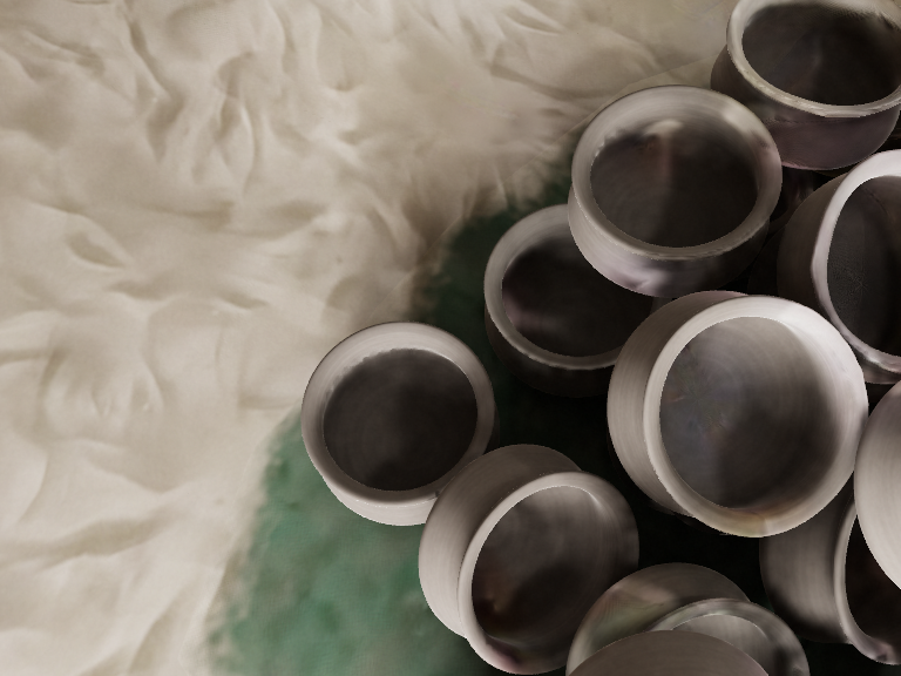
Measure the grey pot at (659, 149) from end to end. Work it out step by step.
Real size ~ 19.0 cm
Edges: (637, 292), (705, 88)
Size in pixels = sqrt((705 - 637)**2 + (292 - 88)**2) = 215 px
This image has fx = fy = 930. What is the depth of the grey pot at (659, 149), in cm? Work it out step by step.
Depth = focal length * real size / size in pixels = 930 * 19.0 / 215 = 82.2 cm
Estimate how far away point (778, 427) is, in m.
0.762
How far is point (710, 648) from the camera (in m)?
0.633
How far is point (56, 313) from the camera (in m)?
1.036
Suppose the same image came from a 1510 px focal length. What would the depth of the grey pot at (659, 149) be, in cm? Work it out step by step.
Depth = focal length * real size / size in pixels = 1510 * 19.0 / 215 = 133.4 cm
